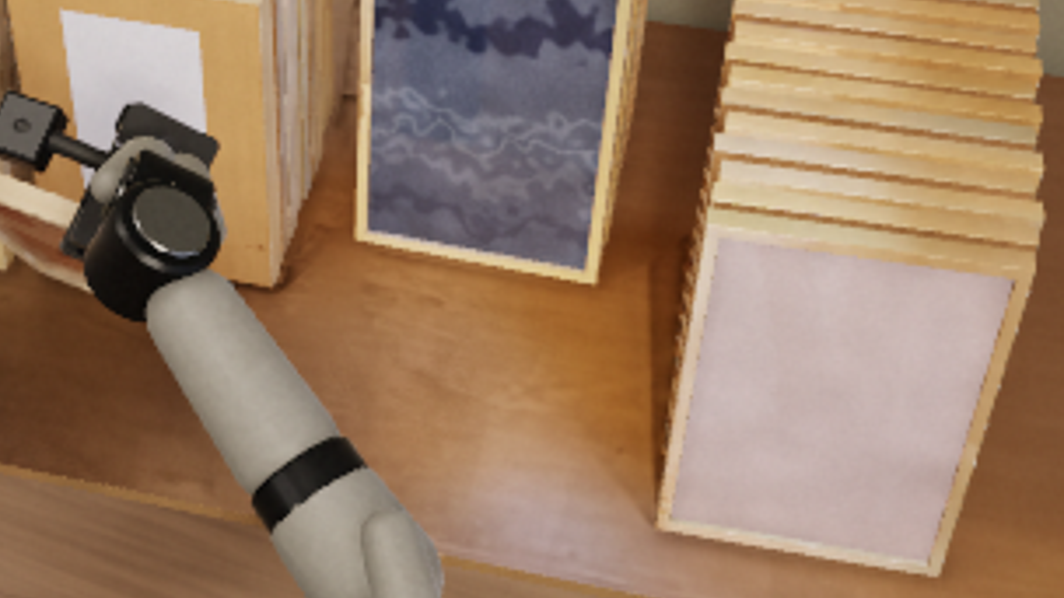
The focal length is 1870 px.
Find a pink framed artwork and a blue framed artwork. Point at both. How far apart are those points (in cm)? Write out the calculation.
Pink framed artwork: pixel (820, 323), depth ≈ 127.1 cm
Blue framed artwork: pixel (505, 113), depth ≈ 149.2 cm
Difference across the image ≈ 23.4 cm
Depth difference = 149.2 − 127.1 = 22.1 cm
Distance = √(difference across the image² + depth difference²) = √(23.4² + 22.1²) = 32.2 cm
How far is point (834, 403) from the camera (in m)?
1.31
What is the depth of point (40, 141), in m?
1.19
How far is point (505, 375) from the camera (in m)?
1.52
